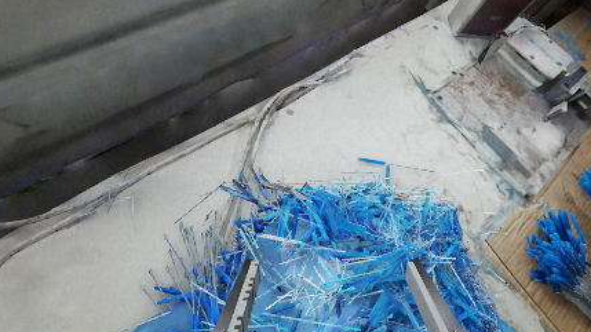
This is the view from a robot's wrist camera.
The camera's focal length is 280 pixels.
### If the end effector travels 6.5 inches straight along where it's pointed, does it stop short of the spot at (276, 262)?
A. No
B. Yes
A

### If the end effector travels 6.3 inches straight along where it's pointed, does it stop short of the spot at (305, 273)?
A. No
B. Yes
A

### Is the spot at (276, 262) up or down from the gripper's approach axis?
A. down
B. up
A

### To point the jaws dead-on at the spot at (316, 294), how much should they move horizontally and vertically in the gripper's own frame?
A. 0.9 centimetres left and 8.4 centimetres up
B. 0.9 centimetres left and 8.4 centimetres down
B

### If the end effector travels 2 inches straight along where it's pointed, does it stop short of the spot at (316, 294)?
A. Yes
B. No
A

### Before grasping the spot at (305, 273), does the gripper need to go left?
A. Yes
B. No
A

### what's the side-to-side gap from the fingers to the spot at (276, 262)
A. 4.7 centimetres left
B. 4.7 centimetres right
A

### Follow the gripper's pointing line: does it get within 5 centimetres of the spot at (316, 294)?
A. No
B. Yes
A

